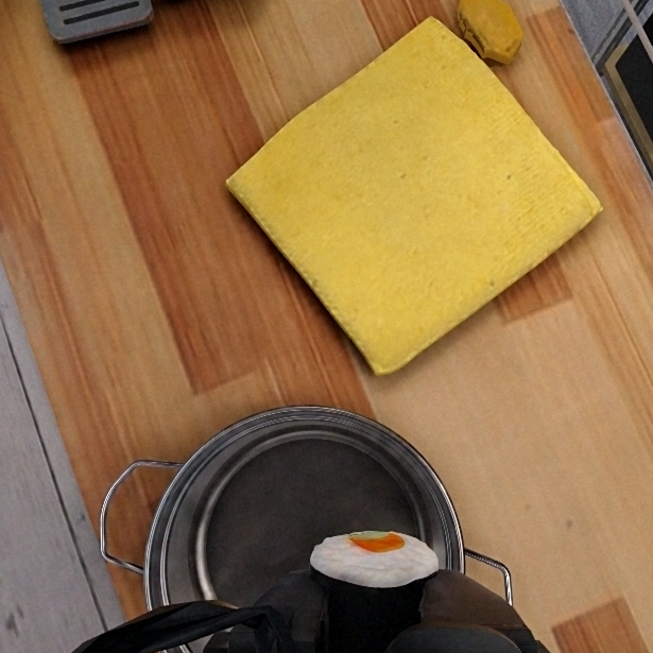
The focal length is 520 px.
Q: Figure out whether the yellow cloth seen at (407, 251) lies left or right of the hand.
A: Right.
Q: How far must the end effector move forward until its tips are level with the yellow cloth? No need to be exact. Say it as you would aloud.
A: Four centimetres.
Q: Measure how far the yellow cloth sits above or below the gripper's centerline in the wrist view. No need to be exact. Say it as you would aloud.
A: Twelve centimetres up.
